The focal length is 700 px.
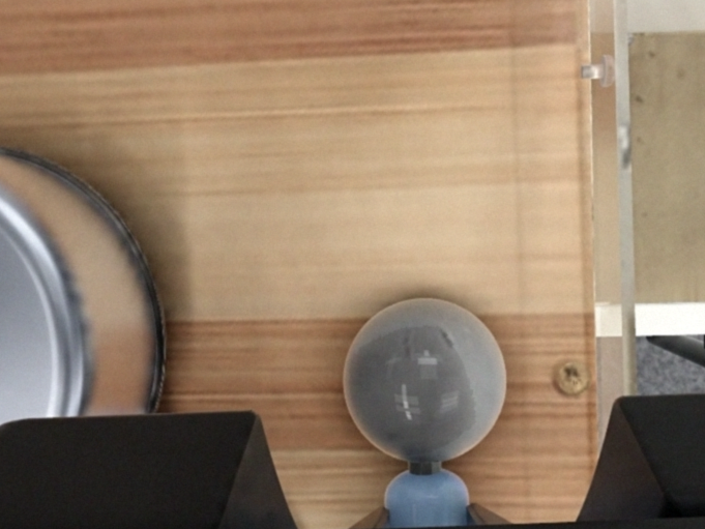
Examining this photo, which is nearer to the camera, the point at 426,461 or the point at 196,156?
the point at 426,461

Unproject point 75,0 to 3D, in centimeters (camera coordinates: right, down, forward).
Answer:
(-6.6, -6.3, 17.4)

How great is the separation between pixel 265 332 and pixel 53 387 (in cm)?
4.6

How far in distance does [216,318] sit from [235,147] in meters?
0.041

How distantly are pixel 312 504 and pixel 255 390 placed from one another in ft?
0.098

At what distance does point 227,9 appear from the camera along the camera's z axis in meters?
0.168

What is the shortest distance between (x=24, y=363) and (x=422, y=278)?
3.32 inches

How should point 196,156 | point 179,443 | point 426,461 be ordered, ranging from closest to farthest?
point 179,443 < point 426,461 < point 196,156

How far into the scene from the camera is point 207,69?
16.9 centimetres

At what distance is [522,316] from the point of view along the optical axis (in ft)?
0.518

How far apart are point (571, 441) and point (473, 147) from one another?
0.071m

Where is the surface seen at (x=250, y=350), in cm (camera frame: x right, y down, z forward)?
(-2.4, 2.0, 16.8)

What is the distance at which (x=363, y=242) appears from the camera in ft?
0.536

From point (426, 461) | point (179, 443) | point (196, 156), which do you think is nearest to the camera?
point (179, 443)

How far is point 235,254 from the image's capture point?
16.8cm

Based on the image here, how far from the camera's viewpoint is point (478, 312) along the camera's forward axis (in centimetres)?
15.9

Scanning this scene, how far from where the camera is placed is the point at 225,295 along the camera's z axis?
16.9 centimetres

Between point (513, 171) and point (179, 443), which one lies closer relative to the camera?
point (179, 443)

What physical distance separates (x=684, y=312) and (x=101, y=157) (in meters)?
0.213

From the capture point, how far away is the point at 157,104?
6.74 inches

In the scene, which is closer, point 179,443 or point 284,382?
point 179,443

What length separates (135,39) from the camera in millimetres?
172

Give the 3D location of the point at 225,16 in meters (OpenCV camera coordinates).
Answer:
(-0.030, -0.058, 0.168)
